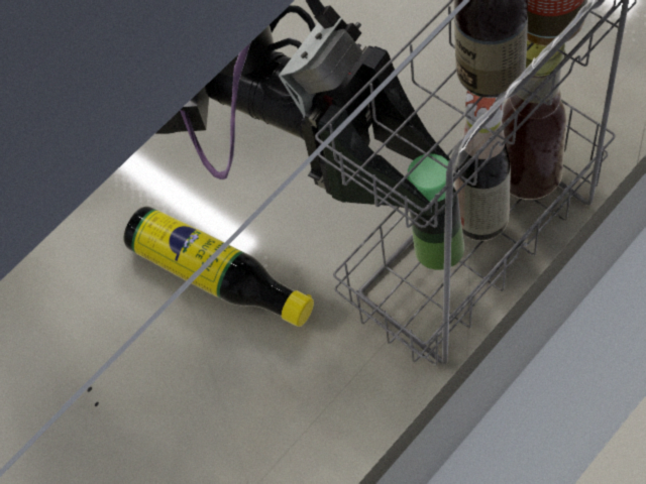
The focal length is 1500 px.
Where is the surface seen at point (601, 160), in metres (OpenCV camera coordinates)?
(0.243, -0.071, 1.310)

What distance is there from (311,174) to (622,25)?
0.894 ft

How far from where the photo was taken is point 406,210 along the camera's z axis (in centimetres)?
105.3

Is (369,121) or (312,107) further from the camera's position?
(369,121)

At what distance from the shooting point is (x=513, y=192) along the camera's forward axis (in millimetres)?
1340

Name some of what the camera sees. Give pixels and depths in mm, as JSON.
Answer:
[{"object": "grey wire rack", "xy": [446, 189], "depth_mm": 1038}]

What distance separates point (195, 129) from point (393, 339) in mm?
249

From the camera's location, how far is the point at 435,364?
1.27 meters

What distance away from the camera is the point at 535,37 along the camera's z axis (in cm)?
113.8

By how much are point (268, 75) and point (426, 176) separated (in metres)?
0.15

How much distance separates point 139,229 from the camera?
1335 millimetres

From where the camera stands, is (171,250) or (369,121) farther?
(171,250)

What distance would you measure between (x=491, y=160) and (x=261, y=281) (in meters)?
0.23

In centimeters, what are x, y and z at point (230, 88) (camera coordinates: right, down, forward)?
(-7.5, -12.4, 120.9)

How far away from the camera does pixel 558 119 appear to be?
4.135 feet

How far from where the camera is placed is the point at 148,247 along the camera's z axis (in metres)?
1.33

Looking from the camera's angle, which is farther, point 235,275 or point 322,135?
point 235,275

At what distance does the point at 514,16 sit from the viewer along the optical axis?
1050 mm
